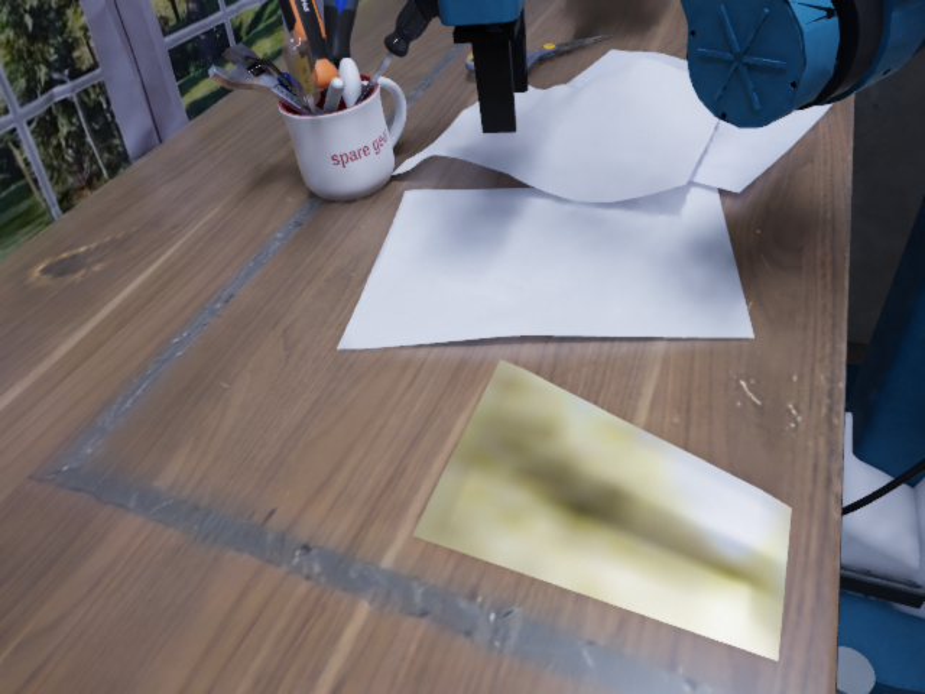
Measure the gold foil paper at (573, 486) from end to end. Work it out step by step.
Physical span: about 18.7 cm
Edge pixels: (457, 447), (786, 560)
Span in pixels = sqrt((786 - 457)^2 + (560 - 447)^2) = 348 px
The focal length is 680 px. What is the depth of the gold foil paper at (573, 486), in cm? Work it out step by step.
Distance from the camera = focal length * physical span / span in pixels = 680 * 18.7 / 348 = 36.5 cm
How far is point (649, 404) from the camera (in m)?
0.43
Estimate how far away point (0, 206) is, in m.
0.65
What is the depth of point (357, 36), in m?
1.00
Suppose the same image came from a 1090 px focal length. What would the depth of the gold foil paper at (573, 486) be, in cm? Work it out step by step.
Distance from the camera = focal length * physical span / span in pixels = 1090 * 18.7 / 348 = 58.6 cm
